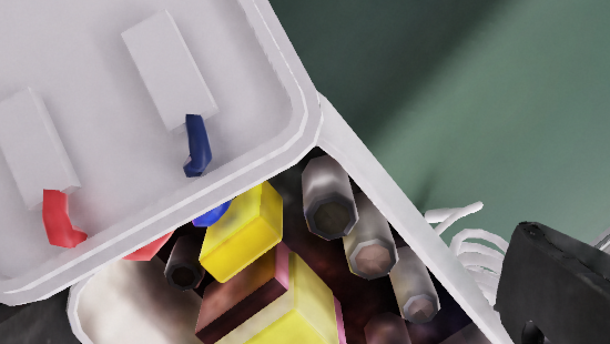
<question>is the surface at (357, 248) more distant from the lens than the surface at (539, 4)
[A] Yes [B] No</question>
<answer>[B]</answer>
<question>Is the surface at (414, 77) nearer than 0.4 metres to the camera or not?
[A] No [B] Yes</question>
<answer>[B]</answer>
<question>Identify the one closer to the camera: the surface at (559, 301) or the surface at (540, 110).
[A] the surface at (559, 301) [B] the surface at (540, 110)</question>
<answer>[A]</answer>
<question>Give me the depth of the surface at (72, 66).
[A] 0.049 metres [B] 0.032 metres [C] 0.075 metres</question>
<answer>[A]</answer>
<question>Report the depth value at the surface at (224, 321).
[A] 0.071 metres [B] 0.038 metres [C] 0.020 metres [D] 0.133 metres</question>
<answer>[A]</answer>
